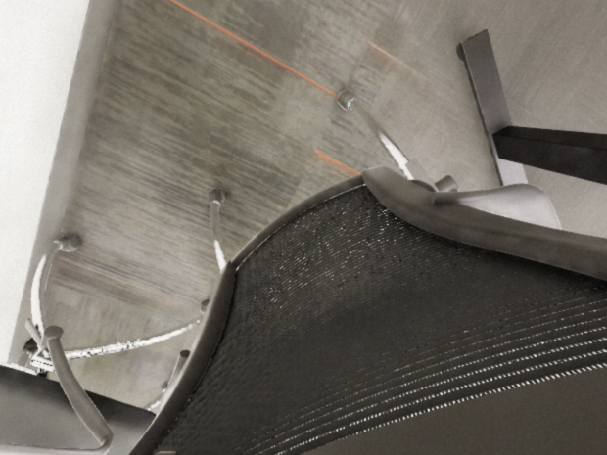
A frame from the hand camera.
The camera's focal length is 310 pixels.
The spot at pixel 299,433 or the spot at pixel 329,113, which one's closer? spot at pixel 299,433
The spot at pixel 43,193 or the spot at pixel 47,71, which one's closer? spot at pixel 47,71
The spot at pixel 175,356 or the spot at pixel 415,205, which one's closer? spot at pixel 415,205
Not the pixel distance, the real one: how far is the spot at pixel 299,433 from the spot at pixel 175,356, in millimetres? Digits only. 1257
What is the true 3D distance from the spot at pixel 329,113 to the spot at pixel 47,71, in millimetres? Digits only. 679
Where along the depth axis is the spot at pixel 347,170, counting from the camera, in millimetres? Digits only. 967
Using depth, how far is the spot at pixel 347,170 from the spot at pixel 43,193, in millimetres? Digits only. 865
